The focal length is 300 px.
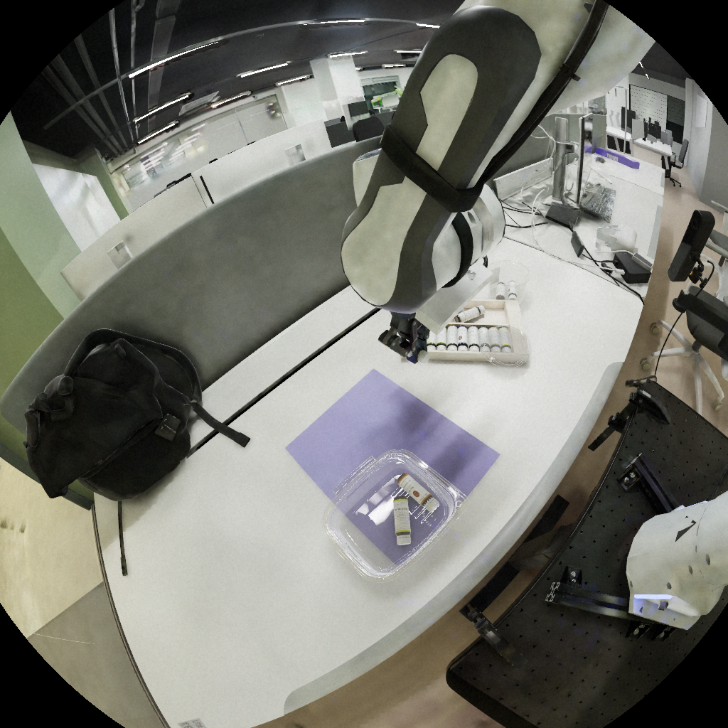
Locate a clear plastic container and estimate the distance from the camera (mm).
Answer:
(372, 512), 408 mm

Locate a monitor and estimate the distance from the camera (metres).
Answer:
(580, 150), 0.694 metres

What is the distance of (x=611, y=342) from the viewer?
0.554 meters

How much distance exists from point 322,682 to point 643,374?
1.888m

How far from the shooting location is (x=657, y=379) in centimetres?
110.1

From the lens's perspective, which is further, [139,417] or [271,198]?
[271,198]

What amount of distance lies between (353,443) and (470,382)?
0.265m

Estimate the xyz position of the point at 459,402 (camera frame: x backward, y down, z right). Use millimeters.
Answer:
(-566, 76, 188)

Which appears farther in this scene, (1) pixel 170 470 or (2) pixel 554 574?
(1) pixel 170 470

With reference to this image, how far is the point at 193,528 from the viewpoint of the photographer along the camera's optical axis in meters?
0.495

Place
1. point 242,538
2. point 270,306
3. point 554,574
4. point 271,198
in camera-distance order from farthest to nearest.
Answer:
point 270,306 → point 271,198 → point 242,538 → point 554,574

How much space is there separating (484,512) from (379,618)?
0.789 ft

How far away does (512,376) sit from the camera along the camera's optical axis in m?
0.573

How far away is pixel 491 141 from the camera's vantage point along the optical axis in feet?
0.375

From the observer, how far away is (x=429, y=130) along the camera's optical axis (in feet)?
0.408

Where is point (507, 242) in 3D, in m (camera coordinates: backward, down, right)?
(-0.901, -0.420, 0.496)

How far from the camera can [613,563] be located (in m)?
0.270

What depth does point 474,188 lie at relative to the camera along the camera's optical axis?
0.150m

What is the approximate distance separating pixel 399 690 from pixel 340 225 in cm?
159.2

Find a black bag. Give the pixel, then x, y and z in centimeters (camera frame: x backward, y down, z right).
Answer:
[109, 424], at (-43.4, 11.8, -50.1)
